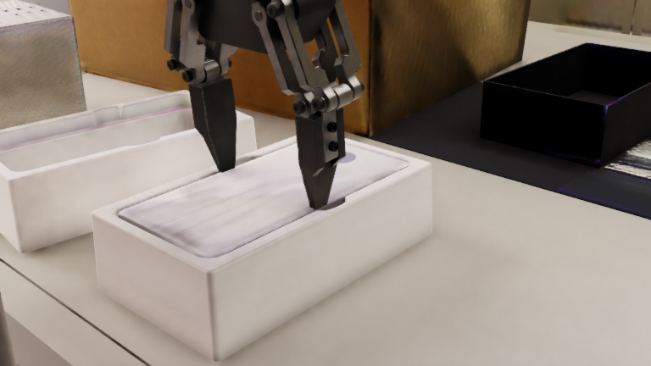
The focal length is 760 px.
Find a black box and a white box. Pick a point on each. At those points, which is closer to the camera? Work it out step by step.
Black box: pixel (529, 106), depth ≈ 57.0 cm
White box: pixel (280, 285), depth ≈ 36.5 cm
Depths: 36.5 < 57.0
Closer to the camera: white box
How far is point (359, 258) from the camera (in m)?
0.409
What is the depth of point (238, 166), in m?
0.440
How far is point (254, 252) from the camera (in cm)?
34.7
